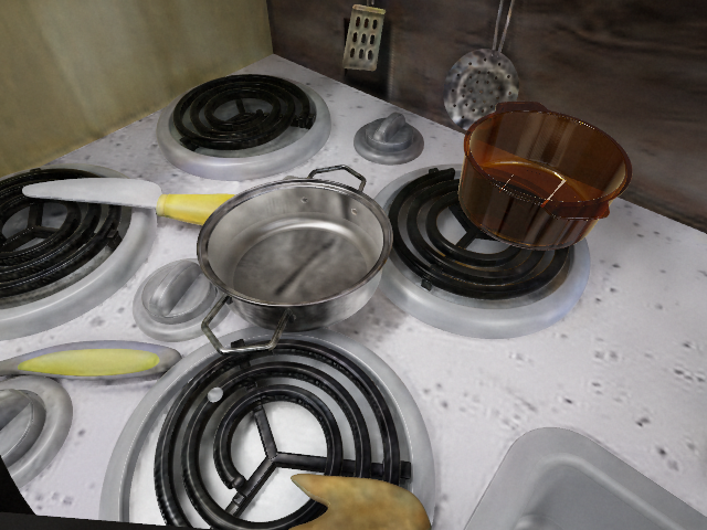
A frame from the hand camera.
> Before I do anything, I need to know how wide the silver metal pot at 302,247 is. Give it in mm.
94
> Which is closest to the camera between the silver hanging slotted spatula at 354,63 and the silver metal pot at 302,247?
silver metal pot
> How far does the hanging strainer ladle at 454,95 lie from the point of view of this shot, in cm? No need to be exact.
30
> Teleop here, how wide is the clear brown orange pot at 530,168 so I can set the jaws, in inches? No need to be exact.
3
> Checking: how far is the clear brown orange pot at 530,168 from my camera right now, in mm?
279
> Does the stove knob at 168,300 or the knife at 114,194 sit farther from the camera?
knife
